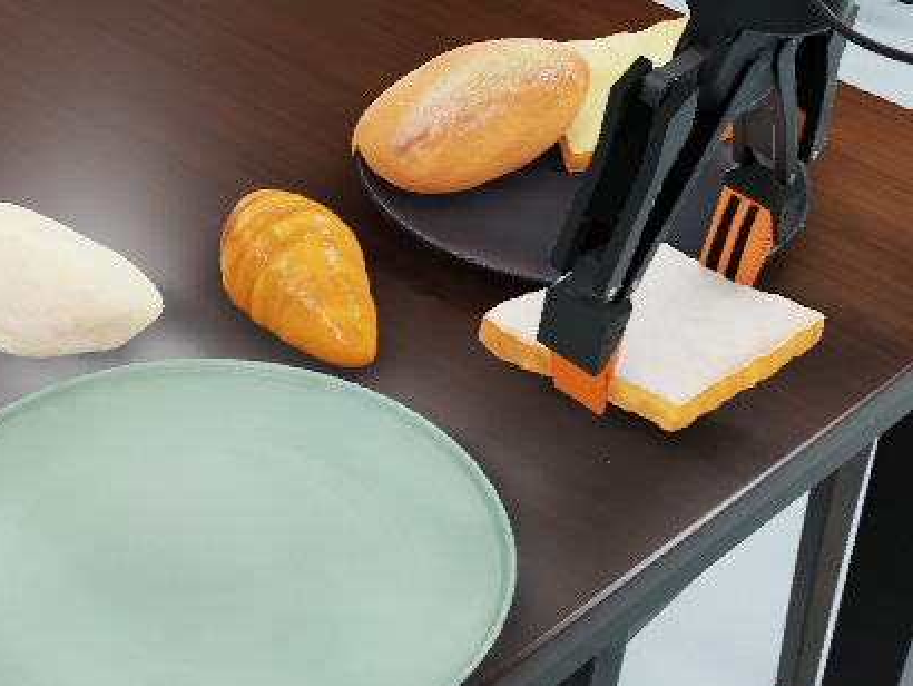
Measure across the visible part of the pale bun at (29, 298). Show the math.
Physical span ~ 6.8 cm
Edges: (3, 351), (65, 227)
Apparent span = sqrt((65 - 3)**2 + (351 - 227)**2) = 139 px
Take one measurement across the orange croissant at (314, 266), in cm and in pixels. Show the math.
Physical span ~ 6.9 cm
Edges: (271, 332), (344, 223)
Apparent span = sqrt((344 - 271)**2 + (332 - 223)**2) = 131 px
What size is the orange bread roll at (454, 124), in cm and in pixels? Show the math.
Physical span ~ 13.9 cm
Edges: (369, 167), (585, 59)
Apparent span = sqrt((585 - 369)**2 + (167 - 59)**2) = 241 px
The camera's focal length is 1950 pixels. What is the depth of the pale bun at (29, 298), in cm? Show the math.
Depth = focal length * physical span / apparent span = 1950 * 6.8 / 139 = 95.4 cm
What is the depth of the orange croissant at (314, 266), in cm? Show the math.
Depth = focal length * physical span / apparent span = 1950 * 6.9 / 131 = 102.7 cm
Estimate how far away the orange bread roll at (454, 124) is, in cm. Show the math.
Depth = focal length * physical span / apparent span = 1950 * 13.9 / 241 = 112.5 cm
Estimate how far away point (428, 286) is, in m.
1.024
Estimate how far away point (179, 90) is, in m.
1.181
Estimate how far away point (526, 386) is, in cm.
95.8
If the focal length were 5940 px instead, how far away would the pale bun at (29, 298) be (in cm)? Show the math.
Depth = focal length * physical span / apparent span = 5940 * 6.8 / 139 = 290.6 cm
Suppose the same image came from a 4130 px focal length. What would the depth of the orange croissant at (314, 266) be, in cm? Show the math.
Depth = focal length * physical span / apparent span = 4130 * 6.9 / 131 = 217.5 cm
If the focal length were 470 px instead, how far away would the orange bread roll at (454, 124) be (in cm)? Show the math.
Depth = focal length * physical span / apparent span = 470 * 13.9 / 241 = 27.1 cm
